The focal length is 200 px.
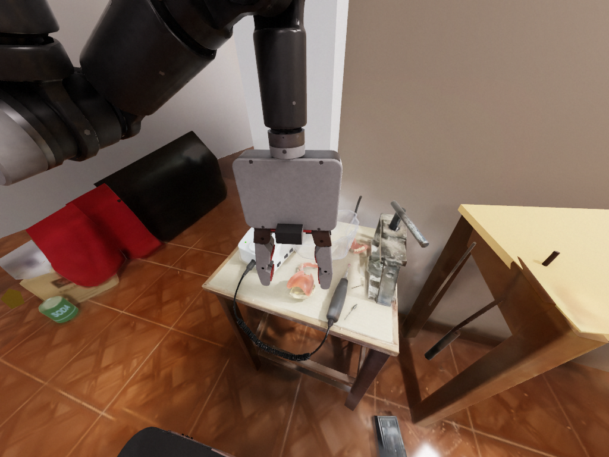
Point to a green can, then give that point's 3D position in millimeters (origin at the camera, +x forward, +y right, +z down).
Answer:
(61, 312), at (1085, -1337, 463)

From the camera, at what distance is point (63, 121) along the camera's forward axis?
0.595 feet

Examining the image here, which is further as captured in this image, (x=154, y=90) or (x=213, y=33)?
(x=154, y=90)

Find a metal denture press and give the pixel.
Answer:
(390,256)

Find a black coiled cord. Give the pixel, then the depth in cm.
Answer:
[263, 346], 49.3 cm

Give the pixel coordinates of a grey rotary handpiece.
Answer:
[331,313]

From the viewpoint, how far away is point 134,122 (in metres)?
0.24

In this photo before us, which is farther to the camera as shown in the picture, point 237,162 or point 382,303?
point 382,303

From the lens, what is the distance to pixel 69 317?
1119 millimetres

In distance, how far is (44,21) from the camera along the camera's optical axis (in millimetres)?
151

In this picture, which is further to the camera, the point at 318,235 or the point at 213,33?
the point at 318,235

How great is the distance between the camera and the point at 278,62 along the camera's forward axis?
18.5cm

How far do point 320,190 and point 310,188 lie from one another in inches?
0.52

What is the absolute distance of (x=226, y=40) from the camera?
0.17m

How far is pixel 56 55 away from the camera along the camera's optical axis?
16.4 centimetres

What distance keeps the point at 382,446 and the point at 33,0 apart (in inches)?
45.81

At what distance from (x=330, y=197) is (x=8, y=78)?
29.7cm

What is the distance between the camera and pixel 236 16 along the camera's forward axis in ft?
0.49

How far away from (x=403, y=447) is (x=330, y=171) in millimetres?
981

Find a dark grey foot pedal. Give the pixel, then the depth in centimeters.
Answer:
(388, 426), 72.0 centimeters

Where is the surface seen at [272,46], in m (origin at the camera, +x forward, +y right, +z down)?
(0.179, -0.029, -0.165)

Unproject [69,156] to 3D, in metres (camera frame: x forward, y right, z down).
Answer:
(0.200, -0.239, -0.073)
